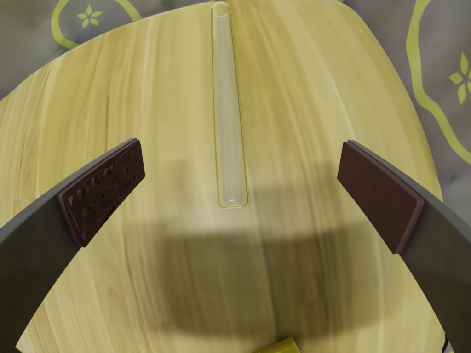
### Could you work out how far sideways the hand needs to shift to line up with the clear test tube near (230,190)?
I'd say 7 mm left.

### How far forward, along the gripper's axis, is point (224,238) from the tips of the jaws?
Point (224,238) is 17 mm ahead.

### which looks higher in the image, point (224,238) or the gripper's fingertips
In the image, the gripper's fingertips appear higher than point (224,238).

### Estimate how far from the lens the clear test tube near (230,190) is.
That's 126 mm.

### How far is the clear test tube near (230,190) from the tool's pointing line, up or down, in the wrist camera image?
Go 27 mm down.

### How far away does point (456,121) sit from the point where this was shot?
It's 105 mm away.

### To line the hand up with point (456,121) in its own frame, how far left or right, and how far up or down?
Move the gripper 175 mm right and 30 mm up.

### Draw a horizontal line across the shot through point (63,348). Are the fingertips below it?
No.

